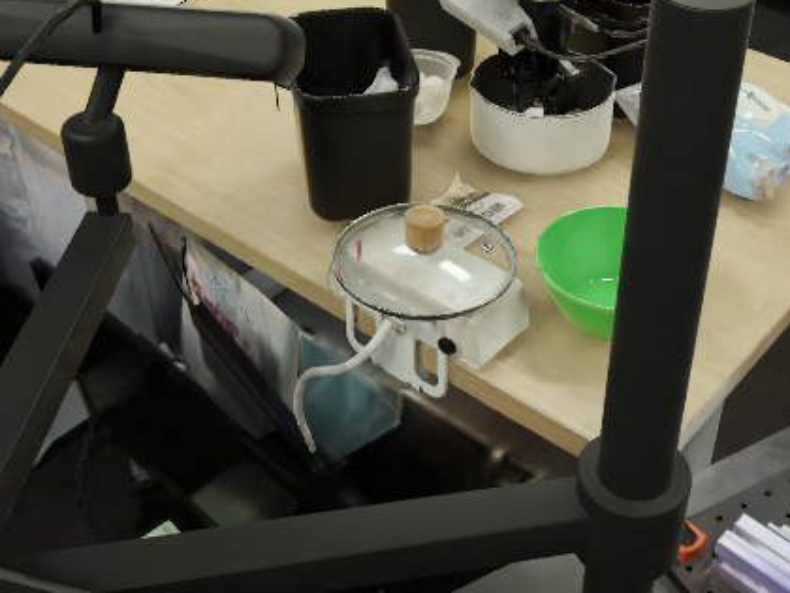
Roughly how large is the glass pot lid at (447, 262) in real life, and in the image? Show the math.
Actual size ≈ 16.8 cm
Endpoints: (331, 262), (517, 262)
Size in pixels = 517 - 331 = 186 px
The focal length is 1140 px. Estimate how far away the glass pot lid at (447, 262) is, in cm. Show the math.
Distance from the camera = focal length · actual size / size in pixels = 1140 · 16.8 / 186 = 103.0 cm
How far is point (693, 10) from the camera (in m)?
0.31
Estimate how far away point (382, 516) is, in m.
0.43
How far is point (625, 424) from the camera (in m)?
0.40
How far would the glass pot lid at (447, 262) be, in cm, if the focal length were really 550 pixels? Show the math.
Distance from the camera = focal length · actual size / size in pixels = 550 · 16.8 / 186 = 49.7 cm
